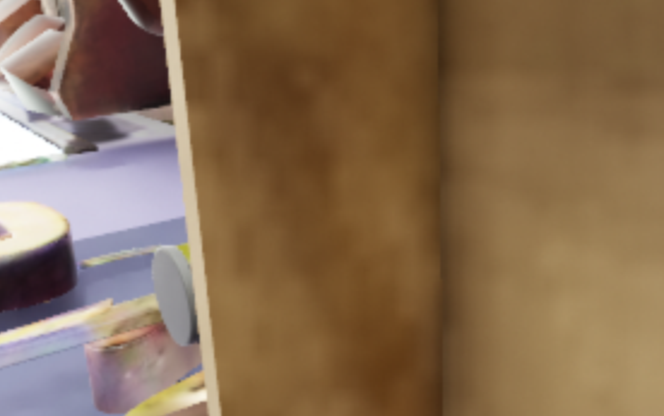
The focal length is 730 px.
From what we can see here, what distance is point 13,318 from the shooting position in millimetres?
1323

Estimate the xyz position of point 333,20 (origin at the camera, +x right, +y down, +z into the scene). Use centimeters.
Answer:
(0.0, -5.4, 21.1)

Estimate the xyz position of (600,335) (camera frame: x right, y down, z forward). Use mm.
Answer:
(74, 35, 203)

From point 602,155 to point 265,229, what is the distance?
0.10 metres

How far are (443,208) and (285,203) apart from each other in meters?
0.06

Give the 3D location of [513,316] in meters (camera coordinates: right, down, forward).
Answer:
(0.057, 0.034, 0.231)

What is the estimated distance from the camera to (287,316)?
0.734 feet

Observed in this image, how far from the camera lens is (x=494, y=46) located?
214 mm

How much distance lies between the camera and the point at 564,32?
0.633 ft

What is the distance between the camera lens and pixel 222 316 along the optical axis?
211mm

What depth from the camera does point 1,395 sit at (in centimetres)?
105.8

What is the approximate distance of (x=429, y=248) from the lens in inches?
9.88

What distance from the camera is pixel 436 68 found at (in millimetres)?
236

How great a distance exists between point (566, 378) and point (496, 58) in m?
0.10

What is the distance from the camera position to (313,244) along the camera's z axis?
0.733 feet
